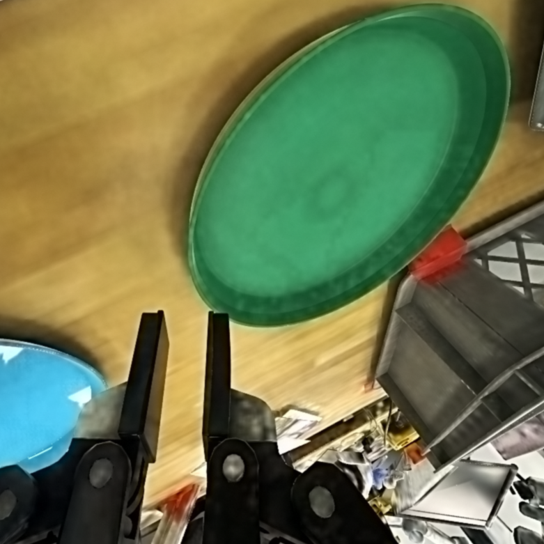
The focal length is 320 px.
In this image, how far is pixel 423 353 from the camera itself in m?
0.365

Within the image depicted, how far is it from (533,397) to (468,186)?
14.6cm

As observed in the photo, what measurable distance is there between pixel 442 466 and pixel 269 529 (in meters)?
0.408

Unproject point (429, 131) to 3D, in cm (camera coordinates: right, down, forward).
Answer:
(8.5, -8.4, 19.2)

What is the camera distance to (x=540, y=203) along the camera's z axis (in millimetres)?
316

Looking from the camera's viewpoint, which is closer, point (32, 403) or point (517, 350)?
point (32, 403)

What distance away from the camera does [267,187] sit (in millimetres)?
161

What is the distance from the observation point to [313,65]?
0.126 m

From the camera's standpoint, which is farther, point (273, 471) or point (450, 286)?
point (450, 286)

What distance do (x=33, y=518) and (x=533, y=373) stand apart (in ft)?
0.930

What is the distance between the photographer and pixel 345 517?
77 mm

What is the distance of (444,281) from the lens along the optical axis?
0.302m

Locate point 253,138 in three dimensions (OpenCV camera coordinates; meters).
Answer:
(-0.010, -0.062, 0.136)

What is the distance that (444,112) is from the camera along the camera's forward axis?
0.187 m

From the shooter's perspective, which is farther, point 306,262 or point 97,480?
point 306,262

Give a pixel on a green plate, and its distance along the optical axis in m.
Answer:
(376, 180), 0.200 m

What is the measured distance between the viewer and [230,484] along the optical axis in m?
0.077

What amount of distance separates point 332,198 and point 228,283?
80 mm

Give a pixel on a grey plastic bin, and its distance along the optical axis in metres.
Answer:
(483, 349), 0.278 metres
